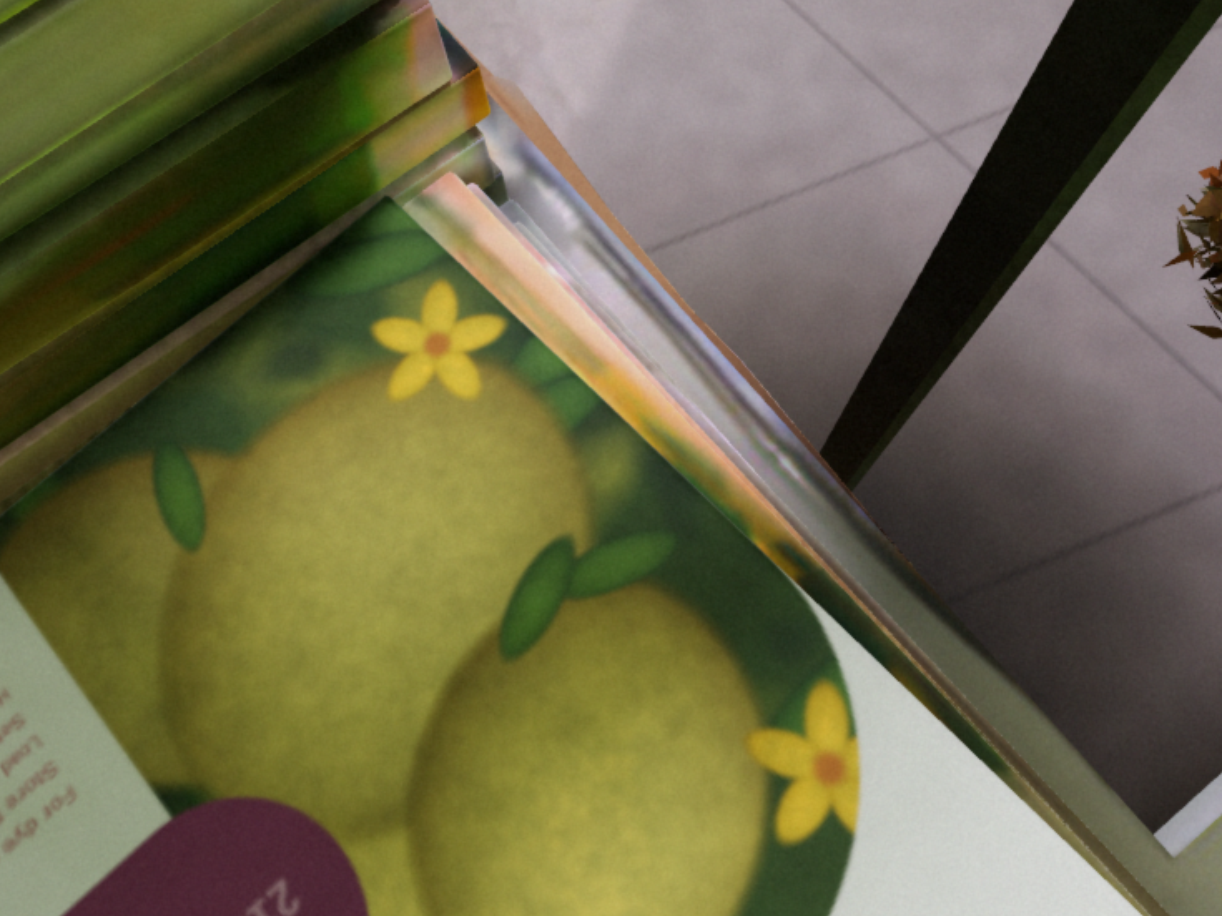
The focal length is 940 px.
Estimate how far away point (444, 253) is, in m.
0.223
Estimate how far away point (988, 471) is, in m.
1.155
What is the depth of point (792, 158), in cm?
128.7
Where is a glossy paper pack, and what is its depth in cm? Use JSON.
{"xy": [202, 175], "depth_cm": 19.4}
